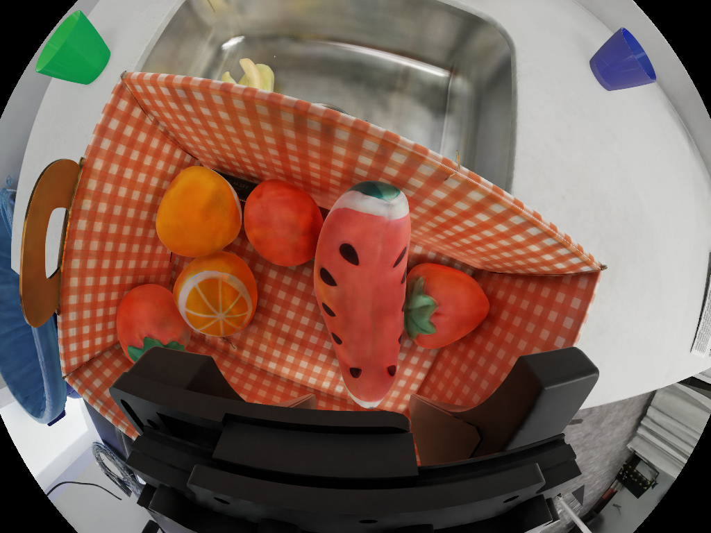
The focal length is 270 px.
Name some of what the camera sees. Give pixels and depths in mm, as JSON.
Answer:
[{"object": "toy strawberry", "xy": [440, 305], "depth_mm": 140}, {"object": "orange plush fruit", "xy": [194, 198], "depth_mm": 118}, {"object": "red toy watermelon slice", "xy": [357, 285], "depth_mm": 120}]

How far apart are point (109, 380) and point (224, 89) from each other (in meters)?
0.170

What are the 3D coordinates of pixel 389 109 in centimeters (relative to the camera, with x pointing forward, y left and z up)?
(31.5, -4.7, 21.4)

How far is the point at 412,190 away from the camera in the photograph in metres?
0.103

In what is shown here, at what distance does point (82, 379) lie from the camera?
8.7cm

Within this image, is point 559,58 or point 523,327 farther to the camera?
point 559,58

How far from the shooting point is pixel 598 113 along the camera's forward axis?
0.598 ft

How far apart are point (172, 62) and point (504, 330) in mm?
431

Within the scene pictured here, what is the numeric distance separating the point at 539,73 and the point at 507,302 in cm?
24.3

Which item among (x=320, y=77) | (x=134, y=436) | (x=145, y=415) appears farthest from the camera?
(x=320, y=77)

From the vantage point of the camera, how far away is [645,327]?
21.9cm

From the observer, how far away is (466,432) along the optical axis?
2.55 inches

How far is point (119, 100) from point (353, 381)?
0.201 meters

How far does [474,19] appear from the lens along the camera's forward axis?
0.614 ft

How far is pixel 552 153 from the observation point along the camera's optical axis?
0.601 feet

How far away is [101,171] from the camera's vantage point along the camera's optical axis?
0.082 metres

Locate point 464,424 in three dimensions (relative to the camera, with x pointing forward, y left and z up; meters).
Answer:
(0.067, -0.034, -0.049)

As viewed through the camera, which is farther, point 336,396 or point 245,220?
point 336,396
